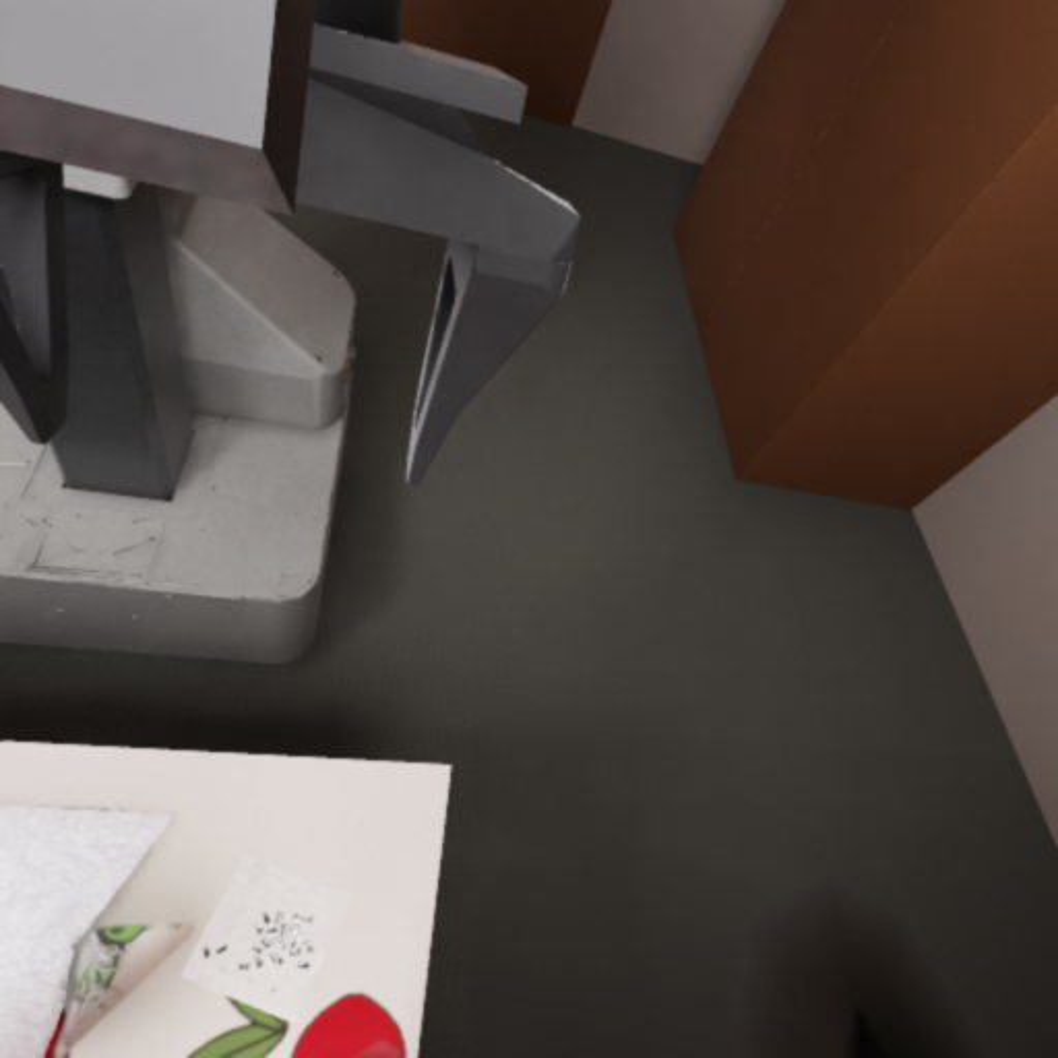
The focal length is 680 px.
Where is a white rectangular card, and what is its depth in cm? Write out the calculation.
Pixel: (319, 901)
Edge pixels: (215, 911), (322, 960)
Apparent size = sqrt((322 - 215)**2 + (960 - 911)**2) = 118 px
Physical size ~ 4.2 cm
Distance = focal length * physical size / apparent size = 680 * 4.2 / 118 = 24.2 cm
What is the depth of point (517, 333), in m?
0.148
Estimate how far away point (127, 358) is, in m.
0.664
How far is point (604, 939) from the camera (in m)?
0.952
